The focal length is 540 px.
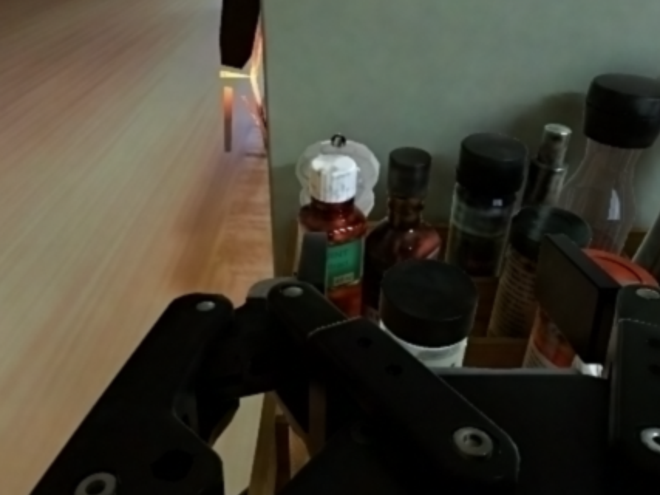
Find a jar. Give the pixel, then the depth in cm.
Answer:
(476,191), 36.4 cm

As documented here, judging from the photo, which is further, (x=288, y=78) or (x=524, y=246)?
(x=288, y=78)

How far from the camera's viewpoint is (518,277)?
0.344 m

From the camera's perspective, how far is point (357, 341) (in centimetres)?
9.6

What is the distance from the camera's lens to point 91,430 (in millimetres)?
81

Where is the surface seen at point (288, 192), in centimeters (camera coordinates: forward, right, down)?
(45.1, -3.5, -4.7)

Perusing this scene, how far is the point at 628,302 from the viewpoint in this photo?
0.118m

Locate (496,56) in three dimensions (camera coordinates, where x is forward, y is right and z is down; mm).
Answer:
(380, 120, -138)

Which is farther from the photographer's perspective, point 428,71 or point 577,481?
point 428,71

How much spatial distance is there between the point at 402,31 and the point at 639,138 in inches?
6.76

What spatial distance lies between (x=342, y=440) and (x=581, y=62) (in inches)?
15.08

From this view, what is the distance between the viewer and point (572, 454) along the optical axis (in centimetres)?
8.1

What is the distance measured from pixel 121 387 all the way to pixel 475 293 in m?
0.212

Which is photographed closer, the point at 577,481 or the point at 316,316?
the point at 577,481

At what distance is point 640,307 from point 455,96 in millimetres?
310

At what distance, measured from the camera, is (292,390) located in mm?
126

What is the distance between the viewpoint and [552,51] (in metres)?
0.377

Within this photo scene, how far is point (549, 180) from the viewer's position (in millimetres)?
361
